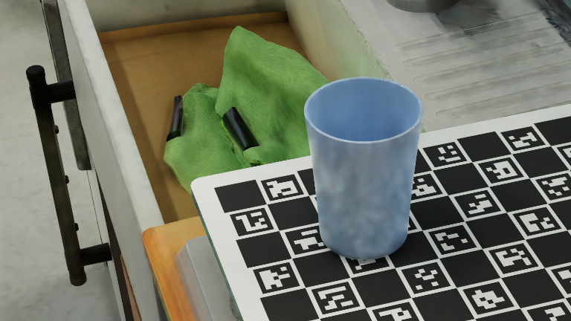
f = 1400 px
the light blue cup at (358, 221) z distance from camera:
58.7 cm.
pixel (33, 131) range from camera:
178.8 cm.
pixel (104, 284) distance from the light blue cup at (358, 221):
98.7 cm.
